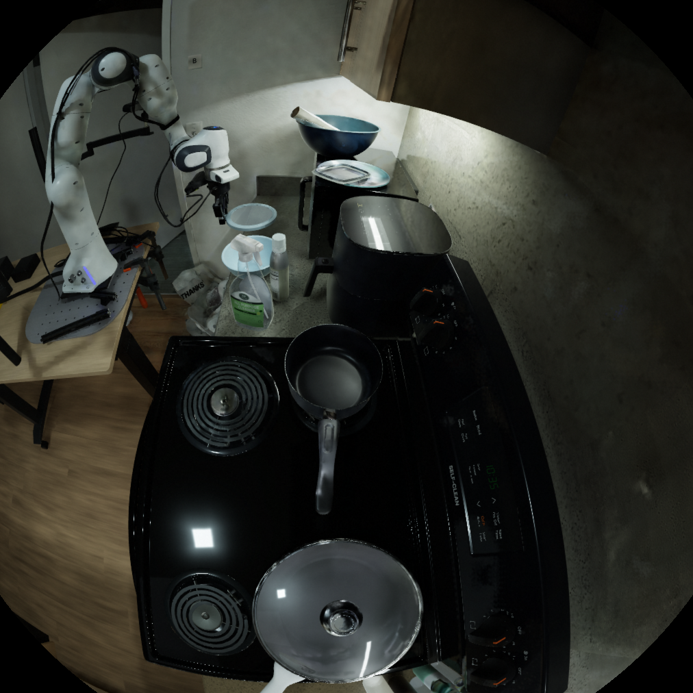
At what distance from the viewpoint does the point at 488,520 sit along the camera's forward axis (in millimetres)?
314

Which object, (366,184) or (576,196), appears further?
(366,184)

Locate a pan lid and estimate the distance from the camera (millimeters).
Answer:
(376, 612), 317 millimeters

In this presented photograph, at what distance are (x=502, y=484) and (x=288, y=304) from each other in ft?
2.299

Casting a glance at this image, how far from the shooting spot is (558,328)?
0.360 metres

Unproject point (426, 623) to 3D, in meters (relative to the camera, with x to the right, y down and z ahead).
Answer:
(0.151, 0.519, 0.361)

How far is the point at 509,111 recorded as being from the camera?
0.923 ft

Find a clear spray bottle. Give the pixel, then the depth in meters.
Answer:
(250, 296), 0.655 meters

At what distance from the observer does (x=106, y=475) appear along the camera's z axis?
3.659 feet

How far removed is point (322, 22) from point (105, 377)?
2.164m

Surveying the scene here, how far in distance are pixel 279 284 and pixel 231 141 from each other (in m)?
0.783

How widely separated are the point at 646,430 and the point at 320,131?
40.45 inches

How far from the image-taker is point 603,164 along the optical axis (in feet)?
0.751

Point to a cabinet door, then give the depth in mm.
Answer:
(384, 31), 226 mm

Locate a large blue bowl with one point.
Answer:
(355, 135)

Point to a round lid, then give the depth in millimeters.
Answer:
[260, 213], 949 millimeters

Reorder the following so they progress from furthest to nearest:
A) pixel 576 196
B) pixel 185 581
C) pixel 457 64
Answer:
pixel 185 581 → pixel 576 196 → pixel 457 64

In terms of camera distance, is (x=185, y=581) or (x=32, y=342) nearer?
(x=185, y=581)

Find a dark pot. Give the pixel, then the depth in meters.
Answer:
(320, 358), 0.664 meters

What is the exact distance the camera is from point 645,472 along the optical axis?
0.186 m

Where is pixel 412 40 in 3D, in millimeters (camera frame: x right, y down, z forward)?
(81, -374, 212)

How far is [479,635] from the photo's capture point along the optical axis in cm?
21.1

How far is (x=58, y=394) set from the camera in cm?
127.5
